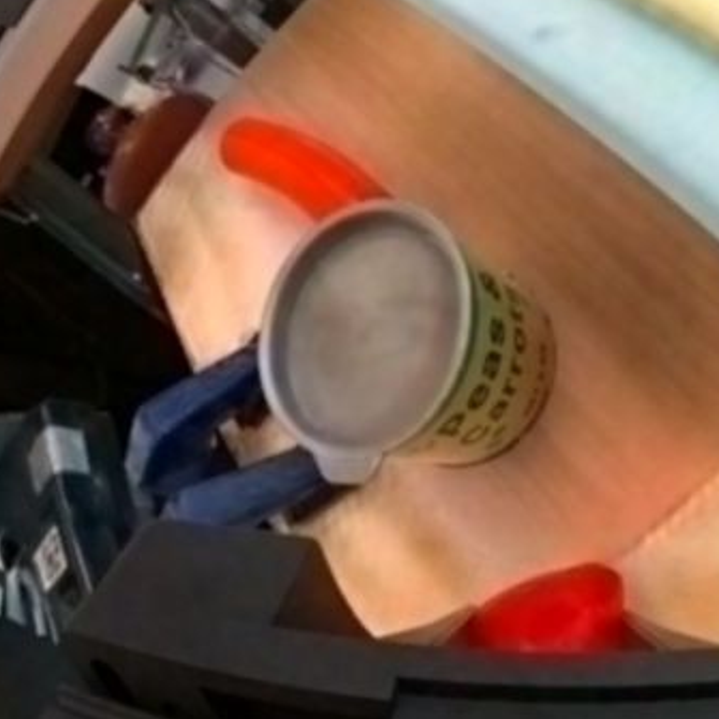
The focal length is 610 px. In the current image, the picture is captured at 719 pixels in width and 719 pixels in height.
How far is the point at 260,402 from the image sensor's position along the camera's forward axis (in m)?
0.235

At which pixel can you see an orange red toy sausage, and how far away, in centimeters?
[265,159], 23.3 centimeters

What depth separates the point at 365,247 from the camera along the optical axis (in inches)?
6.34

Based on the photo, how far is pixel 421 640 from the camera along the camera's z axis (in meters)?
0.100

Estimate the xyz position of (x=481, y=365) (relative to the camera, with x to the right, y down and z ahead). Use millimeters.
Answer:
(28, 1, 138)

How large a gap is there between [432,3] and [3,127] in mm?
258

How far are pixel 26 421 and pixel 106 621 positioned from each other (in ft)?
1.790

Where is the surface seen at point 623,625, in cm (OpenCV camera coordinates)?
(5.7, 6.2, 12.0)

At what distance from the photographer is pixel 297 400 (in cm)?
16.6

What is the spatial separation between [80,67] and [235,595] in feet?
0.934

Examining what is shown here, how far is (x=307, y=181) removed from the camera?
21.3 cm

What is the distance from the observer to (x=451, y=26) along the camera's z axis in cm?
12.7

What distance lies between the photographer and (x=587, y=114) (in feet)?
0.322

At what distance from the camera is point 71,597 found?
1.382 feet

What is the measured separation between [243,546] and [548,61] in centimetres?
9.6
